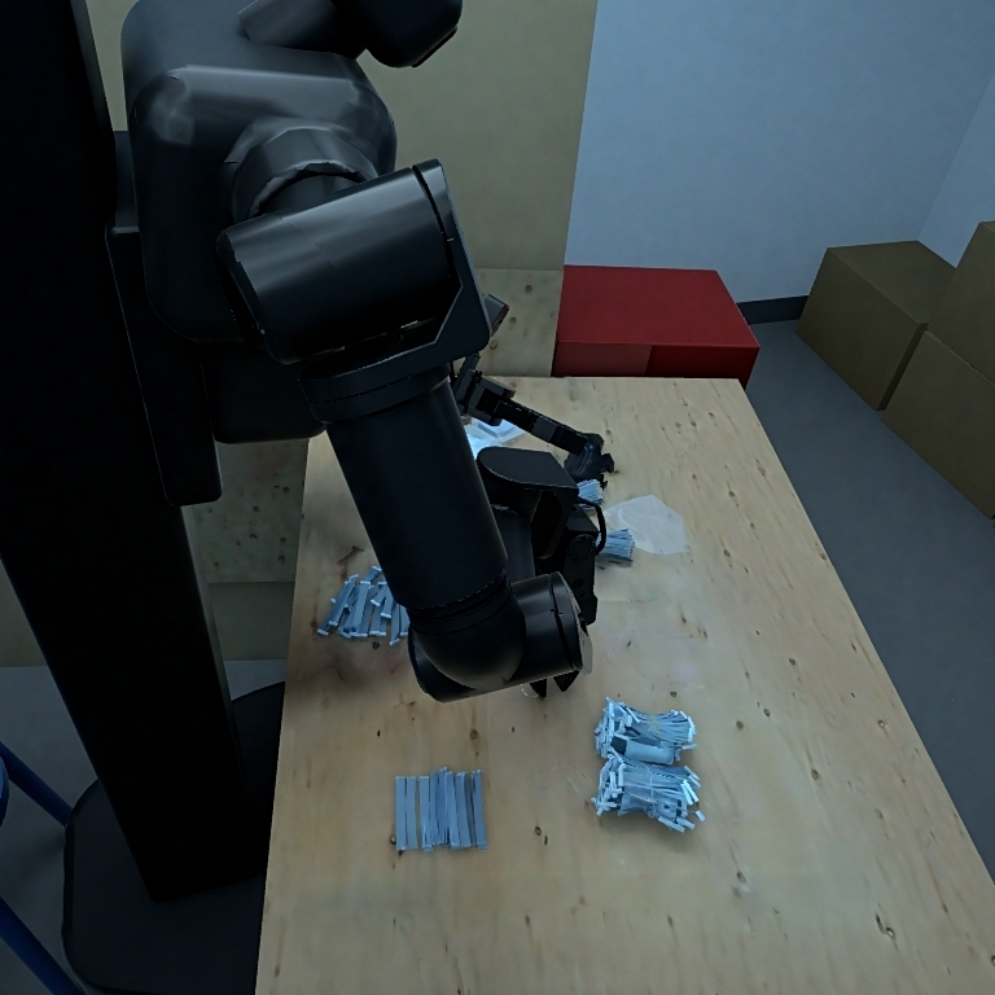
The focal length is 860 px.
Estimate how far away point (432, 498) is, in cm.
53.5
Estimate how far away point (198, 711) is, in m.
1.020
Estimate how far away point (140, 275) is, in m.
0.620
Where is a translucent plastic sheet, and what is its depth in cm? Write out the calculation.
Pixel: (667, 531)
Opposite edges: (620, 502), (685, 551)
Span in pixels = √((685 - 620)² + (551 - 502)²) = 81 px
Physical span ≈ 12.4 cm
Depth = focal length · physical span / span in pixels = 860 · 12.4 / 81 = 131.7 cm
